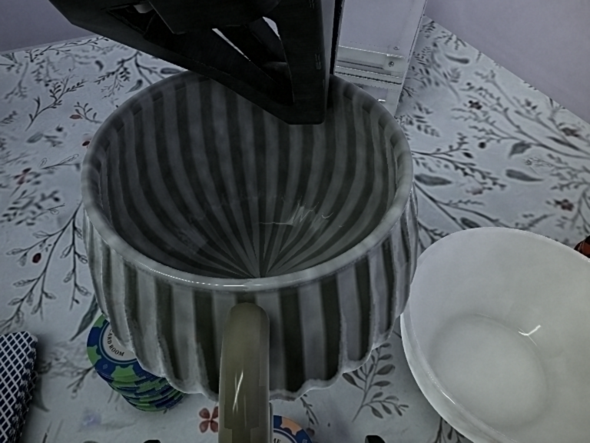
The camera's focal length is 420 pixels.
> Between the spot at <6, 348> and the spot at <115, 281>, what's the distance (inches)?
about 7.8 in
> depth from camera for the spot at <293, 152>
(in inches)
about 6.8 in
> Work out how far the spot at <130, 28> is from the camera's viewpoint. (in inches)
about 3.9 in
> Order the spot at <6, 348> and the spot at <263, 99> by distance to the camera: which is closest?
the spot at <263, 99>
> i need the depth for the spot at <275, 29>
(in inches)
about 15.3 in
